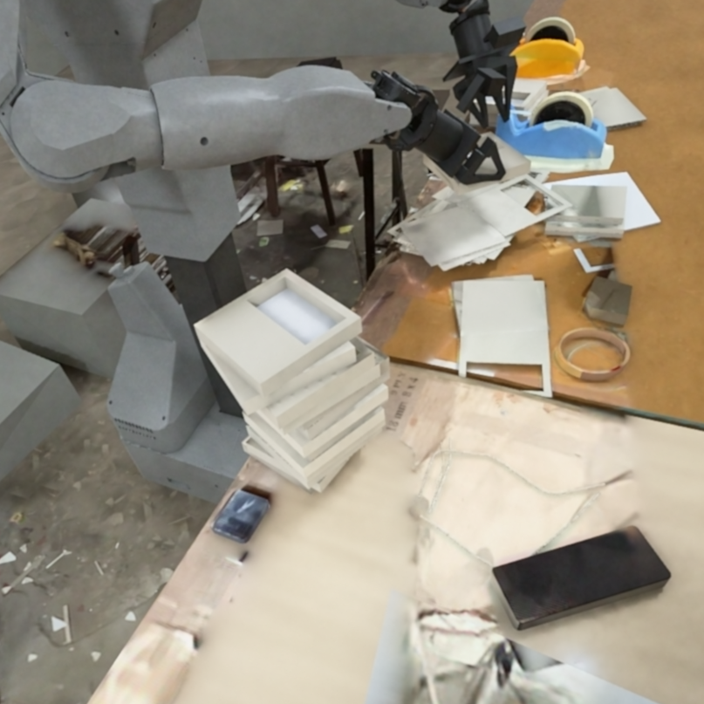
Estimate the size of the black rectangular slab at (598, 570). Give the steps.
True size ≈ 16.4 cm
Opposite edges: (500, 601), (656, 553)
Size in the image = √((656 - 500)² + (601 - 553)²) = 163 px
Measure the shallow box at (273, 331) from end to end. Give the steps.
True size ≈ 12.4 cm
Opposite edges: (226, 363), (327, 295)
Size in the image = √((327 - 226)² + (363 - 295)²) = 122 px
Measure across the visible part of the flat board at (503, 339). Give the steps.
True size ≈ 11.9 cm
Opposite edges: (460, 339), (548, 339)
Size in the image = 548 - 460 = 88 px
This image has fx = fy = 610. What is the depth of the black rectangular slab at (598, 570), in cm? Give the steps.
Distance from the camera = focal length · true size / size in the image = 610 · 16.4 / 163 = 61.4 cm
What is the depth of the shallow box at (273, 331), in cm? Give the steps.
Distance from the camera = focal length · true size / size in the image = 610 · 12.4 / 122 = 62.0 cm
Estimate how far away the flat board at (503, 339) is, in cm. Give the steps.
Distance from the camera = focal length · true size / size in the image = 610 · 11.9 / 88 = 82.5 cm
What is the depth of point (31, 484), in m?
2.022
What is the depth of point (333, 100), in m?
0.757
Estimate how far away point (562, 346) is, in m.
0.860
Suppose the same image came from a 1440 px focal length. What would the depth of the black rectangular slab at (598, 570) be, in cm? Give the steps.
Distance from the camera = focal length · true size / size in the image = 1440 · 16.4 / 163 = 144.9 cm
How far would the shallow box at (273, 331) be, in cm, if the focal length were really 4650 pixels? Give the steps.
Distance from the camera = focal length · true size / size in the image = 4650 · 12.4 / 122 = 472.6 cm
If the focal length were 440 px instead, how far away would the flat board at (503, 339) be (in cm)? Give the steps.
Distance from the camera = focal length · true size / size in the image = 440 · 11.9 / 88 = 59.5 cm
